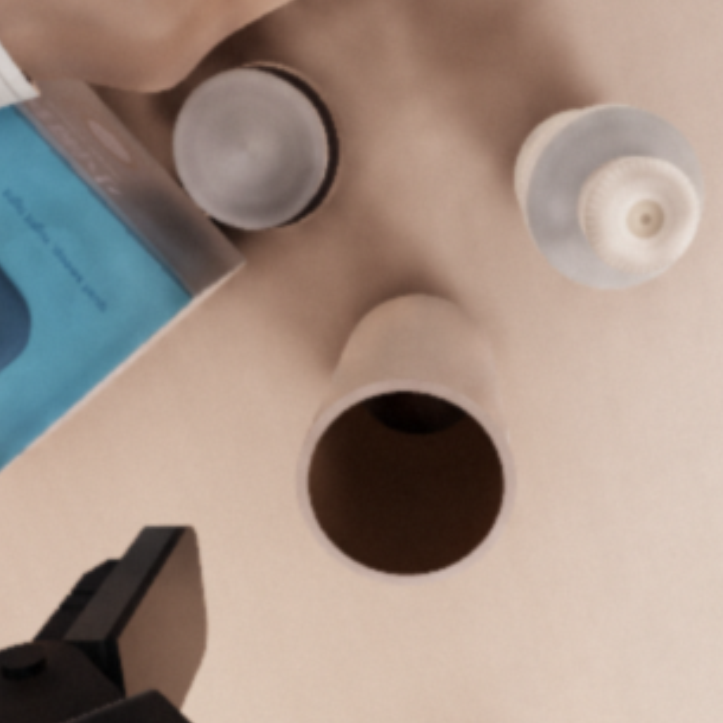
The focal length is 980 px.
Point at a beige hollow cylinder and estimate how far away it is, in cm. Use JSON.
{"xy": [416, 344], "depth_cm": 22.1}
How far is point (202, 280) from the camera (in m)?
0.23
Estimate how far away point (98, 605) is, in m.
0.12
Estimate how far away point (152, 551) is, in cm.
13.7
